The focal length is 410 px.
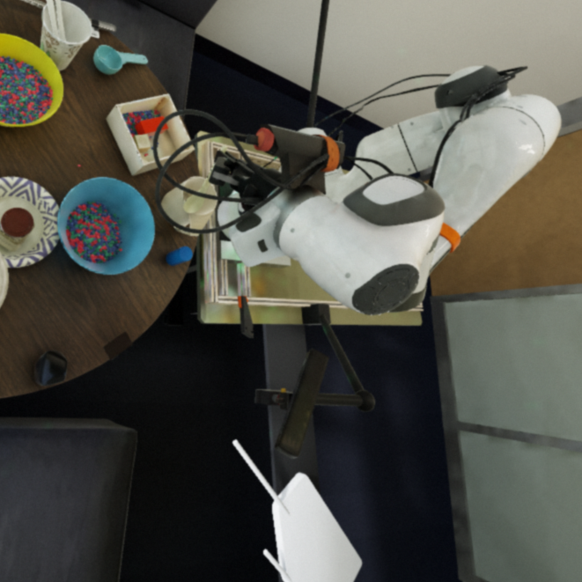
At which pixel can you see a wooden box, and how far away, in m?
(115, 124), 0.716 m

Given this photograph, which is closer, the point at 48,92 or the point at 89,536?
the point at 48,92

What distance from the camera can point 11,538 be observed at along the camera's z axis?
112.1cm

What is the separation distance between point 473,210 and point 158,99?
0.605 metres

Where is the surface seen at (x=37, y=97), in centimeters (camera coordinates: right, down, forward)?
(-45.8, -35.0, 61.7)

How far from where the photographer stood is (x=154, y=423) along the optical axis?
5.954 feet

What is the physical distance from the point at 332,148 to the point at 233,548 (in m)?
2.008

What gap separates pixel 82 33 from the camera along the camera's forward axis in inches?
24.80

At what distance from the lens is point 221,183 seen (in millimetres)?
557

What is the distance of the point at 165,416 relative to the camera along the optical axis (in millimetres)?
1850

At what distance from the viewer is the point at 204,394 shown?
199.3 cm

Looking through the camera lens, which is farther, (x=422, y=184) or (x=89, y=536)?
(x=89, y=536)

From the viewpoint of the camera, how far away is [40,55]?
0.594 m

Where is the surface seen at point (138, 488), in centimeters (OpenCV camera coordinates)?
(-63.6, 77.5, 175.2)

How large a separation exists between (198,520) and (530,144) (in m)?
1.903

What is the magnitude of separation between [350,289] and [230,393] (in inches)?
69.27

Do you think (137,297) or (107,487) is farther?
(107,487)

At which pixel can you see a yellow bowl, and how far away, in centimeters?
(22, 47), 57.7 centimeters

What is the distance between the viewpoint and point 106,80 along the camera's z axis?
0.738 meters
